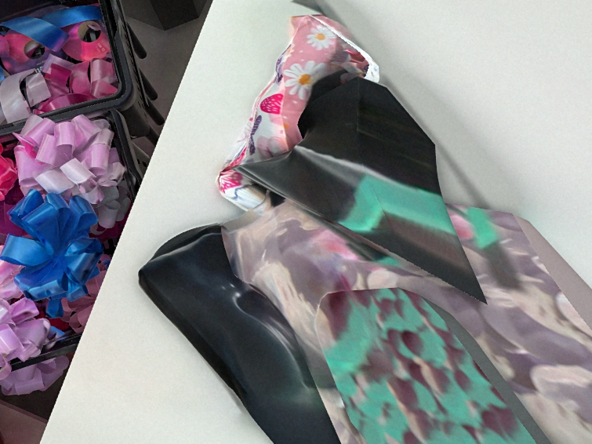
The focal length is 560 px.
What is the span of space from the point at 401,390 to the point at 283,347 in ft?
0.334

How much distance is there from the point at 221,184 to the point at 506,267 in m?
0.257

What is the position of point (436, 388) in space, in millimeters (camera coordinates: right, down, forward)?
(111, 131, 444)

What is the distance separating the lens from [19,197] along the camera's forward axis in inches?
29.52

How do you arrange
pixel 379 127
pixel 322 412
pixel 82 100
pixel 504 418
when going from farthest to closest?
pixel 82 100, pixel 379 127, pixel 322 412, pixel 504 418

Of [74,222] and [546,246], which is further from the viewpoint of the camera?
[74,222]

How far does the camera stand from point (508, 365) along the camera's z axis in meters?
0.457

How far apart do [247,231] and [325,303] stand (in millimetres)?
93

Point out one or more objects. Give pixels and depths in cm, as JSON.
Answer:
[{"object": "blue bow", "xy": [53, 248], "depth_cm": 68.2}, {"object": "loose blue ribbon", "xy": [45, 28], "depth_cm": 87.4}, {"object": "pink floral wrapping", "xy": [299, 75], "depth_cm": 51.7}, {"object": "folded black strip", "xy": [383, 195], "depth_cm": 46.9}, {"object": "loose white ribbon", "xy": [34, 81], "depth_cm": 87.1}]

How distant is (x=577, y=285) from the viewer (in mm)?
489

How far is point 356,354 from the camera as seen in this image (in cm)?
45.1

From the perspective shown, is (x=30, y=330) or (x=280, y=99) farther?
(x=30, y=330)

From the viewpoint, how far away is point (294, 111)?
20.17 inches

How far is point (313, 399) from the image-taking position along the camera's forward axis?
0.470m

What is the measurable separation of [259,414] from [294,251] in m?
0.139

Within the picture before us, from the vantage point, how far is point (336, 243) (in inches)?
18.72

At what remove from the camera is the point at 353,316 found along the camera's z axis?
45.8 centimetres

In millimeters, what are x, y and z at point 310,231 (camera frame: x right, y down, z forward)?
(12, 8, 480)
